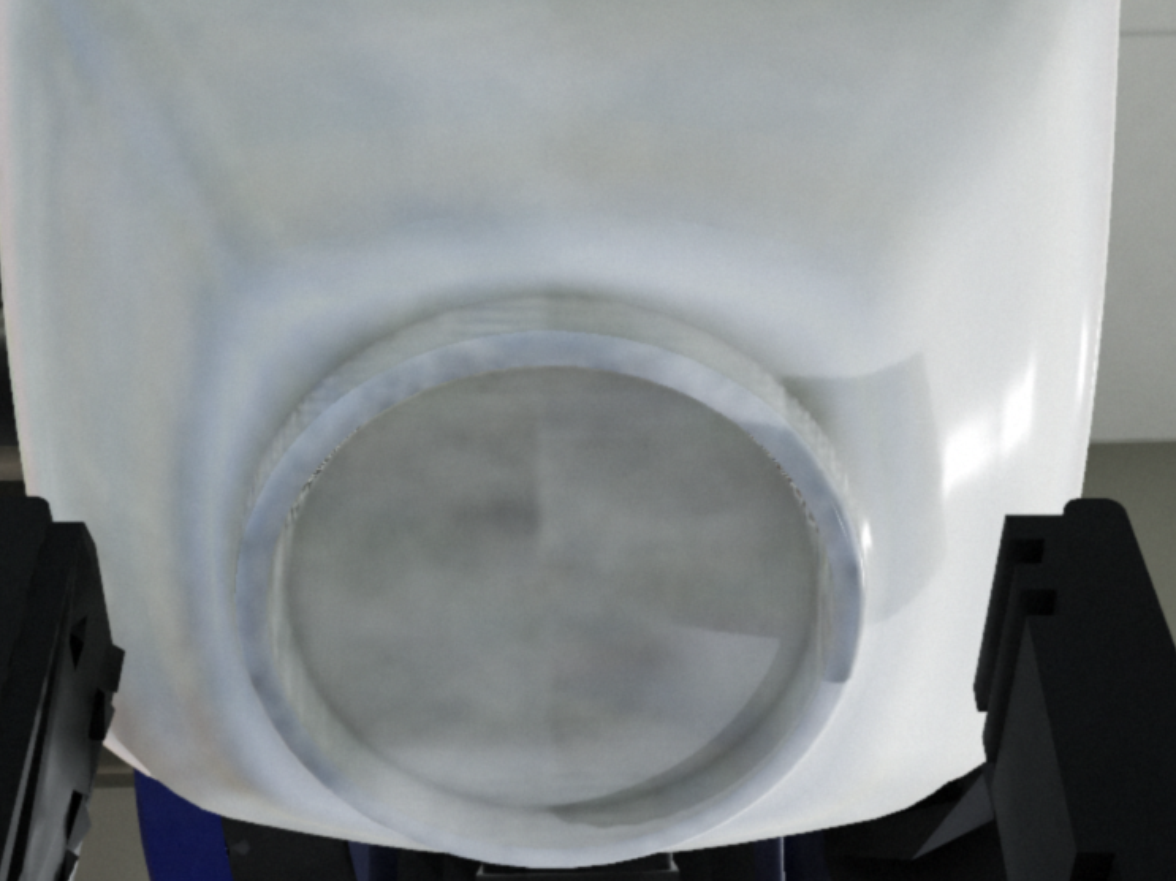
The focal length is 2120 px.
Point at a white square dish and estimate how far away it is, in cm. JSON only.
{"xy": [643, 348], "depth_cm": 12.6}
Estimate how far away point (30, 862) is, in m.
0.114
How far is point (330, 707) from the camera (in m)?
0.140
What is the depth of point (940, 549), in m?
0.143
